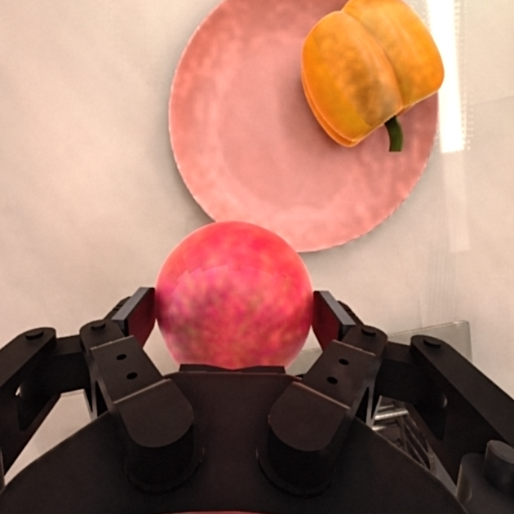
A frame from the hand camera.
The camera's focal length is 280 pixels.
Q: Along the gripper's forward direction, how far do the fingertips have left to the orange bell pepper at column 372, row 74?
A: about 2.6 centimeters
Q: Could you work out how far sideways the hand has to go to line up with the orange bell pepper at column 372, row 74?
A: right: 7.7 centimeters
